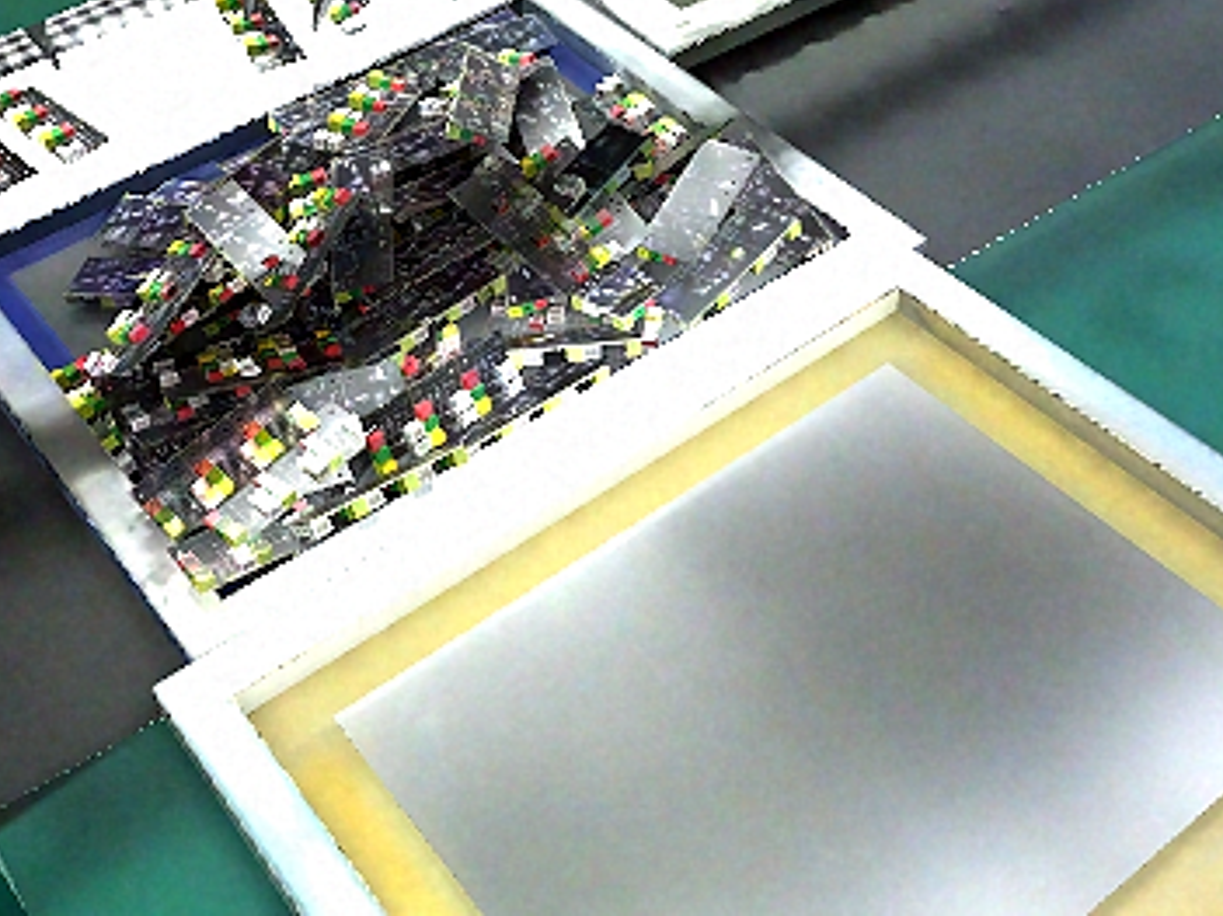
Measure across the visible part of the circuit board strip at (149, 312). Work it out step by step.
Physical size: about 10.6 cm
Edges: (103, 376), (199, 244)
Size in pixels = sqrt((199 - 103)^2 + (376 - 244)^2) = 163 px
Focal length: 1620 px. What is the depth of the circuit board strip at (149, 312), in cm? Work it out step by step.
Depth = focal length * physical size / size in pixels = 1620 * 10.6 / 163 = 105.3 cm
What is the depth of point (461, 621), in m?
0.842
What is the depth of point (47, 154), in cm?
115.9
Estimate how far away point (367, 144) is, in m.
1.100
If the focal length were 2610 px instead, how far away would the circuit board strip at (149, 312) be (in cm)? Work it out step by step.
Depth = focal length * physical size / size in pixels = 2610 * 10.6 / 163 = 169.7 cm
